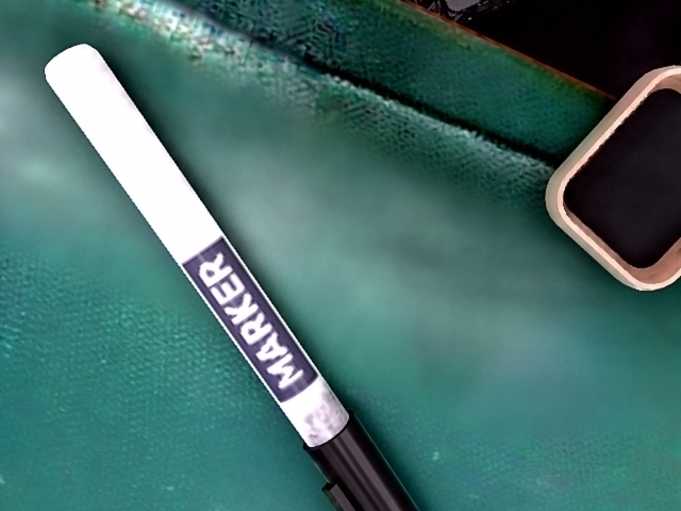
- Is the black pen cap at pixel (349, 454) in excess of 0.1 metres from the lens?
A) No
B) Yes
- B)
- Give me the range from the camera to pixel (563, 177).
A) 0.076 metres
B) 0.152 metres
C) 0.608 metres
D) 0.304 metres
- B)
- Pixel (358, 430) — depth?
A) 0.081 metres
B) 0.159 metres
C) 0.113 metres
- B)
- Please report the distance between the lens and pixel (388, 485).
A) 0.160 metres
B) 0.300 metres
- A)
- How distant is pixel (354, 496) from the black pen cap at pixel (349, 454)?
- 0.011 metres
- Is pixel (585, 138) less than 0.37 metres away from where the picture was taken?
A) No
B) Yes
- B)
